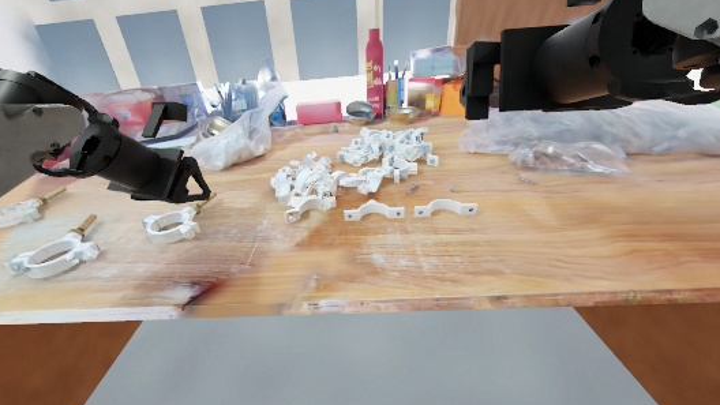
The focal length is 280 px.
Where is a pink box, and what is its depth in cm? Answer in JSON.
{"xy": [327, 108], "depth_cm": 87.7}
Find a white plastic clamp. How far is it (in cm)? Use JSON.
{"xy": [368, 207], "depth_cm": 42.3}
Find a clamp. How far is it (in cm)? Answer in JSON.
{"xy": [11, 218], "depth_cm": 48.6}
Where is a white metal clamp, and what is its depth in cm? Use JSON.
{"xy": [173, 217], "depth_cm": 44.2}
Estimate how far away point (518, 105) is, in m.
0.24
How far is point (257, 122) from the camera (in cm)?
73.8
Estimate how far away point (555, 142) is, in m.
0.53
